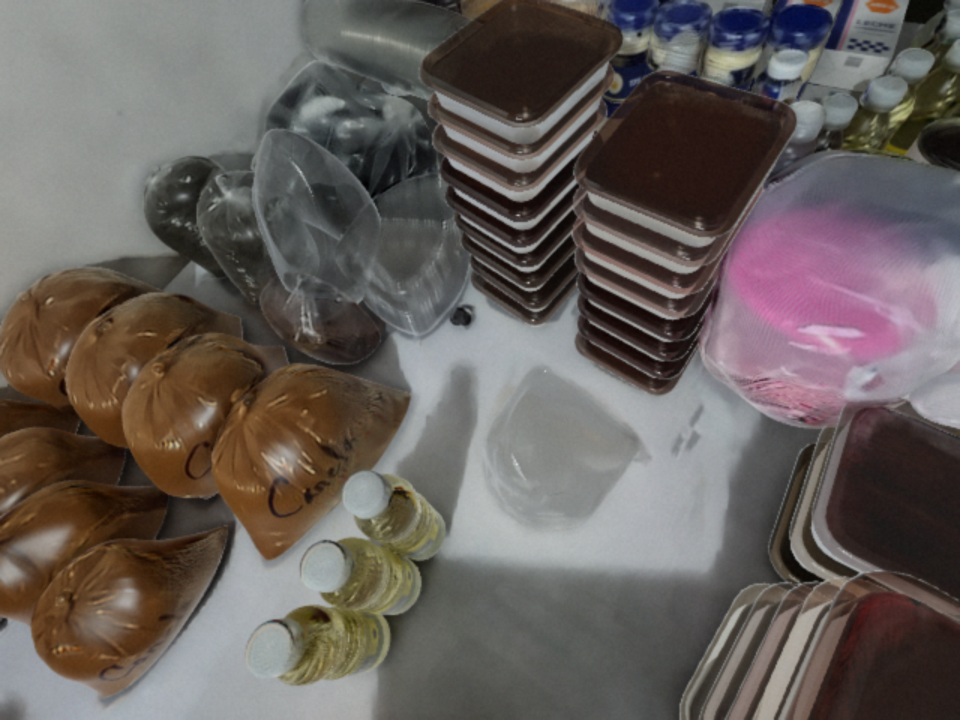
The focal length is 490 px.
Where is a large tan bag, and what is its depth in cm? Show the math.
Position in the image: (185, 410)
Endpoints: (151, 480), (231, 336)
Size in pixels = sqrt((231 - 151)^2 + (480 - 336)^2) = 165 px
Actual size: about 15.1 cm
Distance from the camera = focal length * actual size / size in pixels = 490 * 15.1 / 165 = 44.8 cm
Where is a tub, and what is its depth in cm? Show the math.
Position in the image: (506, 45)
Endpoints: (461, 116), (575, 9)
Size in pixels = sqrt((575 - 461)^2 + (116 - 9)^2) = 156 px
Actual size: about 12.3 cm
Distance from the camera = focal length * actual size / size in pixels = 490 * 12.3 / 156 = 38.6 cm
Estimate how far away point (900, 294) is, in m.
0.34
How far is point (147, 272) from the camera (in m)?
0.64
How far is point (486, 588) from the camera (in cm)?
43.7
